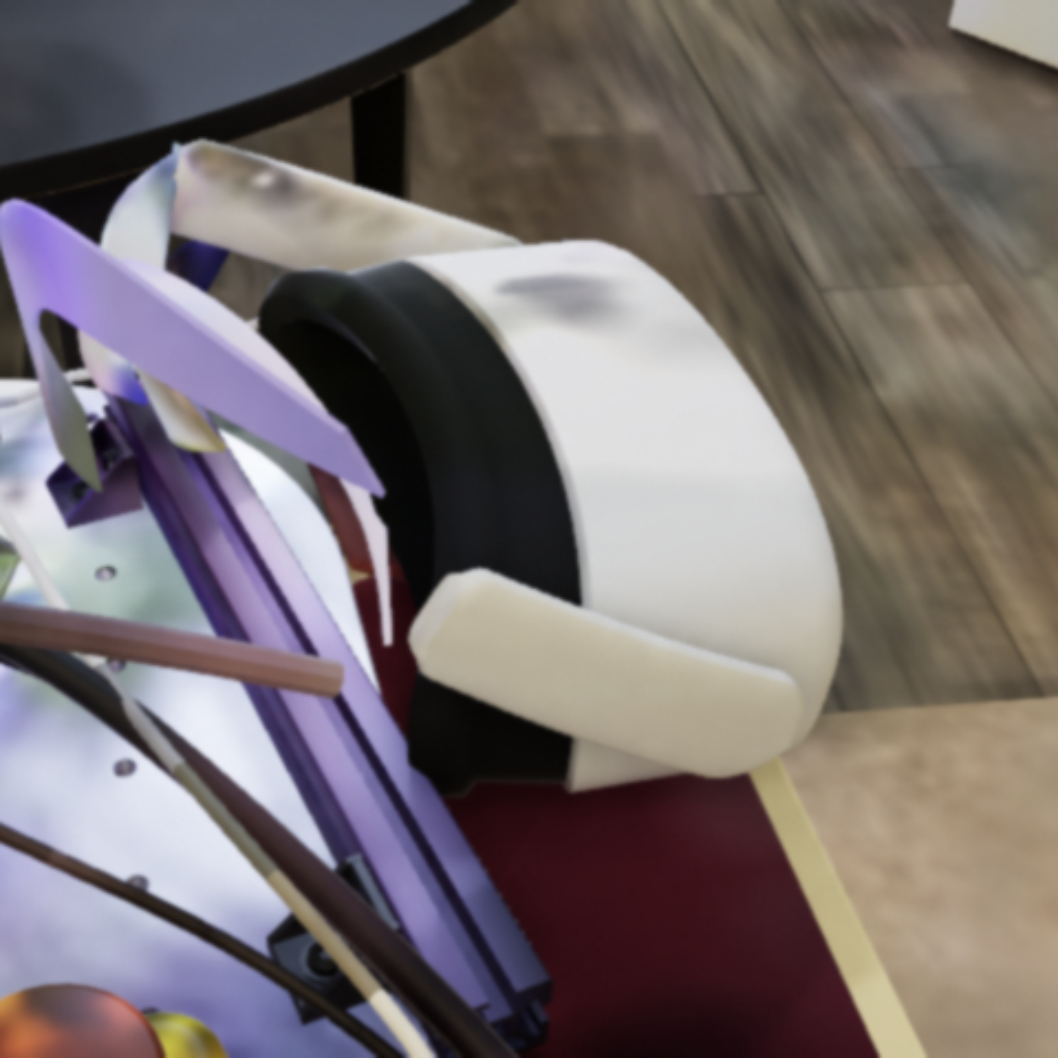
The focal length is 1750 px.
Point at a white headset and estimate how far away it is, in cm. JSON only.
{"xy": [560, 633], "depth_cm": 39.9}
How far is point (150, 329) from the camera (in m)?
0.432
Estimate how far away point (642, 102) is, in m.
2.386
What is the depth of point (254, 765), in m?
0.473
